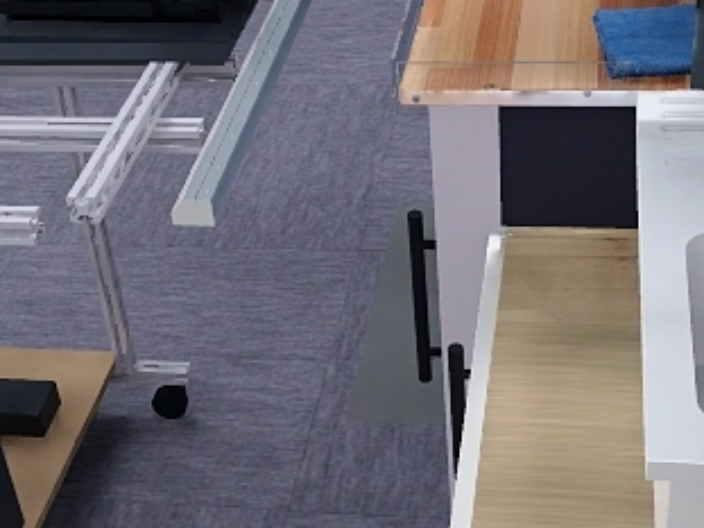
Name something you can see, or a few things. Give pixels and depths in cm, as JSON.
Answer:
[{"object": "black handled door", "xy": [419, 252], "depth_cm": 106.0}]

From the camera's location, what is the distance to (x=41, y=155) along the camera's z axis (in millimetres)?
2154

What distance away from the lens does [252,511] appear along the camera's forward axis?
145.5 centimetres

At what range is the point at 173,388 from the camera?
1556 millimetres

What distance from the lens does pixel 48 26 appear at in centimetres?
107.9

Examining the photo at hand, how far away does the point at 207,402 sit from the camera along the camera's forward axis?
5.291ft

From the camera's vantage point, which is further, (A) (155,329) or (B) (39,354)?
(A) (155,329)

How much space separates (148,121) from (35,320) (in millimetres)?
866

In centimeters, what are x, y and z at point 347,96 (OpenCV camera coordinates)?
(-0.8, -28.3, 223.6)

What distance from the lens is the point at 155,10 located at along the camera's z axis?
1.065 meters

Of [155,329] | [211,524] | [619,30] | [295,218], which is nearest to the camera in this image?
[619,30]

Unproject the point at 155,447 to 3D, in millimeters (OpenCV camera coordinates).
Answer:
(-230, 214, 1553)

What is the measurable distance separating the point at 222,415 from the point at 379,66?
920 mm

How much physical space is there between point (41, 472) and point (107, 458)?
0.480 ft

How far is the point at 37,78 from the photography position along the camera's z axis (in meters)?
1.098

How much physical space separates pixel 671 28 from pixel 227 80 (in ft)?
1.142

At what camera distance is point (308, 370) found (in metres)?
1.646

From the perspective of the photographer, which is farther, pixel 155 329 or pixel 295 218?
pixel 295 218
